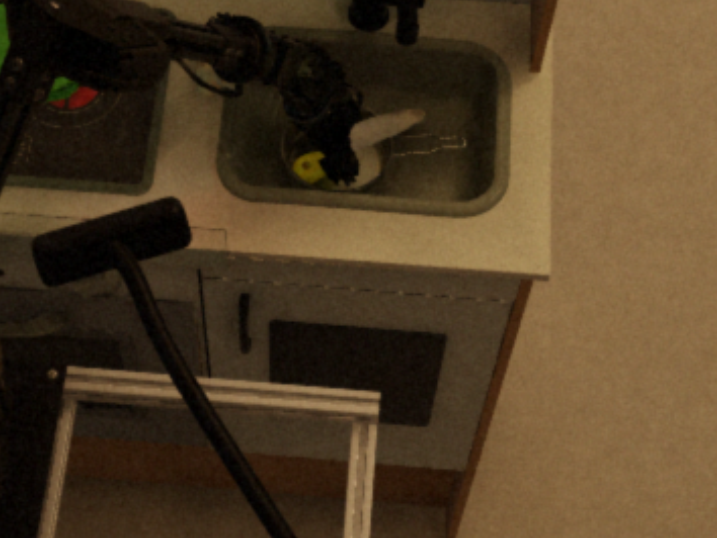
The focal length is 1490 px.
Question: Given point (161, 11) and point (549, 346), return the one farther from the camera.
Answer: point (549, 346)

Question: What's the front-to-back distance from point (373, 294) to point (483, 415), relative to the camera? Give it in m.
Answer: about 0.20 meters

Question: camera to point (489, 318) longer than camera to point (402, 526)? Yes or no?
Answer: no

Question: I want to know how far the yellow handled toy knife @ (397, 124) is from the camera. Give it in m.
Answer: about 1.31 meters

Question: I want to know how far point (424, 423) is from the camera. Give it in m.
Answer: about 1.49 meters

